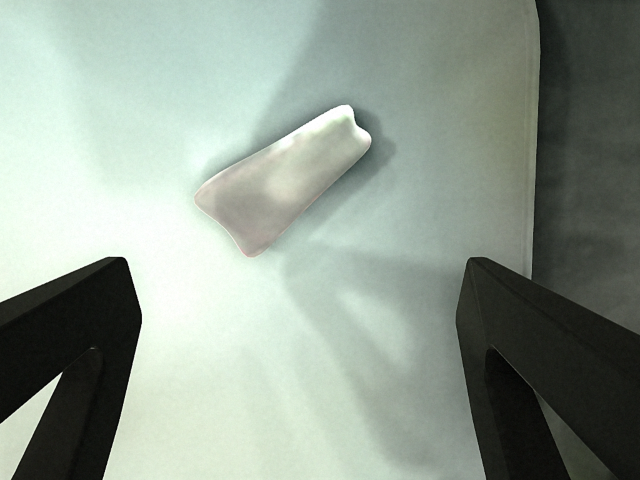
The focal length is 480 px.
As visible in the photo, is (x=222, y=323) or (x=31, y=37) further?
(x=222, y=323)

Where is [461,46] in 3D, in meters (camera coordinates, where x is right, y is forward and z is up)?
(0.028, 0.095, 0.039)

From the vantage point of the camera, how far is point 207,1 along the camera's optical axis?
0.091 m

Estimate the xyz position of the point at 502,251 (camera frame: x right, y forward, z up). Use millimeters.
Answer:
(45, 116, -3)

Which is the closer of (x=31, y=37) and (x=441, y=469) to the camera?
(x=31, y=37)

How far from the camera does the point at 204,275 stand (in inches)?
4.67

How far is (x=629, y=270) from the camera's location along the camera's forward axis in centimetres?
15.3

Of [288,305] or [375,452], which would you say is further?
[375,452]

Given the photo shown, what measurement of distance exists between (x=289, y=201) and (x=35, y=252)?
66mm

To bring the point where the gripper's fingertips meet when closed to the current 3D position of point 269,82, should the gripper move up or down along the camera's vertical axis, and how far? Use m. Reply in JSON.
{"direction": "up", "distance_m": 0.040}

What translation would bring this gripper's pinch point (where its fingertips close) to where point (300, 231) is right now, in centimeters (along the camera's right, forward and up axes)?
(-0.1, 3.2, 1.0)

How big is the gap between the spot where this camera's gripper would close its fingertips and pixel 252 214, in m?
0.024

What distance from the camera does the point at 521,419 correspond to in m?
0.065

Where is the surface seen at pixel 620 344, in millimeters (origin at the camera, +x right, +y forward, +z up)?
(28, 44, -10)

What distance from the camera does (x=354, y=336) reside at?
0.127 m

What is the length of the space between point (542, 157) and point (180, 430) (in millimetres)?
133

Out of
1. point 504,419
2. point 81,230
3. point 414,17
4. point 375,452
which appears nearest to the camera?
point 504,419

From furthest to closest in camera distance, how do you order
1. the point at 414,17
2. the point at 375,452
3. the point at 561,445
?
1. the point at 561,445
2. the point at 375,452
3. the point at 414,17

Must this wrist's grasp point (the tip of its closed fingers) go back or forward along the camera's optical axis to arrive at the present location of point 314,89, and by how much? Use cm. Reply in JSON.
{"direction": "forward", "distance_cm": 1.8}

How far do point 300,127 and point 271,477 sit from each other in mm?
113

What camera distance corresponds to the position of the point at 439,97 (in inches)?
3.92

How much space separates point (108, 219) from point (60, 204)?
0.011 metres

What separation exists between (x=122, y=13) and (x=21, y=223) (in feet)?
0.180

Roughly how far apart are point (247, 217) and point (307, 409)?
0.069 meters

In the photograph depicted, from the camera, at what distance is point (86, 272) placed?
67mm

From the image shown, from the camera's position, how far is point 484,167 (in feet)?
0.349

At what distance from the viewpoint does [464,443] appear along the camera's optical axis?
0.146 metres
